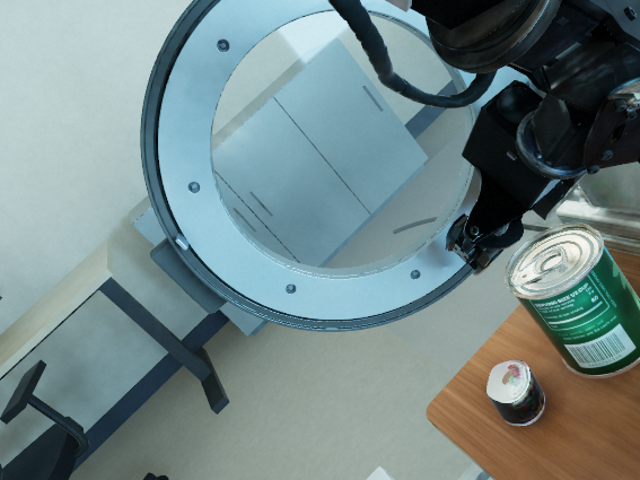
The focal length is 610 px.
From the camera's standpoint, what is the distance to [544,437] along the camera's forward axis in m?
0.395

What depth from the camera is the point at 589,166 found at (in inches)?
10.48

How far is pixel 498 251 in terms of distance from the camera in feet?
1.081

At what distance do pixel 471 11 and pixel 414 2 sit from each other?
1.7cm

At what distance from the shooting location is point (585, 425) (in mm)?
382

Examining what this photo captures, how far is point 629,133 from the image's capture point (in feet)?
0.801

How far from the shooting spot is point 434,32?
189 millimetres

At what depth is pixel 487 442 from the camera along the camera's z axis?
1.395 ft

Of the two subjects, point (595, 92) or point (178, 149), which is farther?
point (178, 149)

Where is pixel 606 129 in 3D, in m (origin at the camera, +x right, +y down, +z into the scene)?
(0.114, -0.044, 0.237)

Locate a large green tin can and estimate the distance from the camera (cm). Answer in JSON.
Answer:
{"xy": [573, 263], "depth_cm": 37.9}

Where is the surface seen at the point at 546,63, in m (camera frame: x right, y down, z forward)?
(0.078, -0.060, 0.205)

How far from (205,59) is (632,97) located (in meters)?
0.227

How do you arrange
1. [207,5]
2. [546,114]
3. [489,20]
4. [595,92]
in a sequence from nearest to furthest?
[489,20]
[595,92]
[546,114]
[207,5]

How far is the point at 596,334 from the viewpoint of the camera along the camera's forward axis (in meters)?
0.379

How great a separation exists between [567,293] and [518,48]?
0.767ft

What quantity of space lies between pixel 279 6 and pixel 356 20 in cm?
22.2

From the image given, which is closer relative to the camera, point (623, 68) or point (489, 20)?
point (489, 20)
